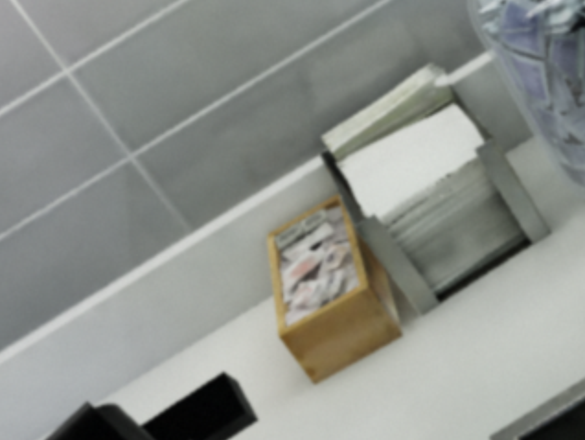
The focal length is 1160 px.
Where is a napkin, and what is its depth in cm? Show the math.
Location: (396, 157)
Opposite edges: (353, 193), (472, 124)
Span in pixels = sqrt((472 - 353)^2 + (193 - 124)^2) = 138 px
Real span ≈ 12.2 cm
Distance = focal length * real span / span in pixels = 1160 * 12.2 / 138 = 102.6 cm
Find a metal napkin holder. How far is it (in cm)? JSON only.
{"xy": [383, 242], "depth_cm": 98.2}
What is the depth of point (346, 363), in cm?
100.9
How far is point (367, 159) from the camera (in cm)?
107.3
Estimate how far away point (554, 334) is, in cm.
91.0
